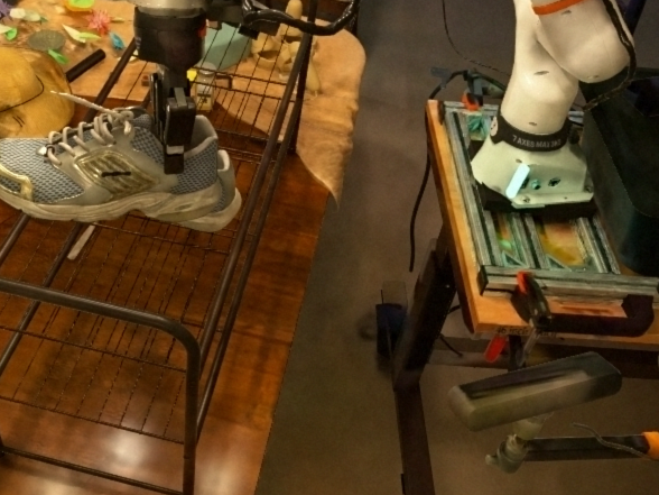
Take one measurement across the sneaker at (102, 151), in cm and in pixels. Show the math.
Actual size ≈ 12.6 cm
Edge pixels: (91, 223), (109, 110)
Apparent size = sqrt((109 - 91)^2 + (223 - 110)^2) = 114 px
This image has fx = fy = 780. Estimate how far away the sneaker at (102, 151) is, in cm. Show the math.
Distance = focal length * actual size / apparent size = 780 * 12.6 / 114 = 86.2 cm
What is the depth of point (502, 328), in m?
1.285
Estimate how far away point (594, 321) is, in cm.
124.7
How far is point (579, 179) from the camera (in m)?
1.402
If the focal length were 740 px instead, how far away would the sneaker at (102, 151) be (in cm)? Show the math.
Distance = focal length * actual size / apparent size = 740 * 12.6 / 114 = 81.8 cm
